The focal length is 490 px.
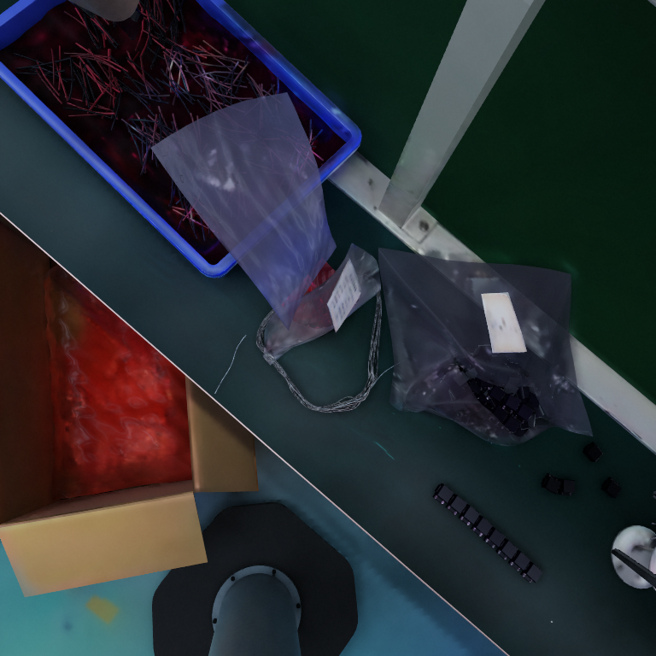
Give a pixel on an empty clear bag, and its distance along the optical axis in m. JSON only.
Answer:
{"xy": [245, 201], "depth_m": 0.509}

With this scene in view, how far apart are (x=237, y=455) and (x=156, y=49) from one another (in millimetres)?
662

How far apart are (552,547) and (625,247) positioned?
397 millimetres

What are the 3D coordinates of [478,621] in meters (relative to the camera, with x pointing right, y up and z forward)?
(0.168, -0.327, 0.547)

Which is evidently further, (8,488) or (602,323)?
(8,488)

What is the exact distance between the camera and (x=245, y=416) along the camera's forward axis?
21.91 inches

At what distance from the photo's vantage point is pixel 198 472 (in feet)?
3.176

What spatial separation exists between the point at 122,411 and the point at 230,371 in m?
0.724

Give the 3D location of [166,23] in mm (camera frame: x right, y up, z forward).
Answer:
(-191, 361, 581)

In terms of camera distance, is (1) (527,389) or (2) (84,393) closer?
(1) (527,389)

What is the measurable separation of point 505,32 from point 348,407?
0.389m

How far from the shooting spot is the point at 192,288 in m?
0.575

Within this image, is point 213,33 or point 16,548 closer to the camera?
point 213,33

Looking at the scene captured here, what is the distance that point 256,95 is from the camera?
576mm

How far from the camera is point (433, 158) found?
465 millimetres

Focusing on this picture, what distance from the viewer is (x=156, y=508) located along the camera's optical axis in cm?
97.0

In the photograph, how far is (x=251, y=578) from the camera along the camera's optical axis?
1151mm

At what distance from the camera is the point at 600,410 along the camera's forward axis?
61.0 centimetres
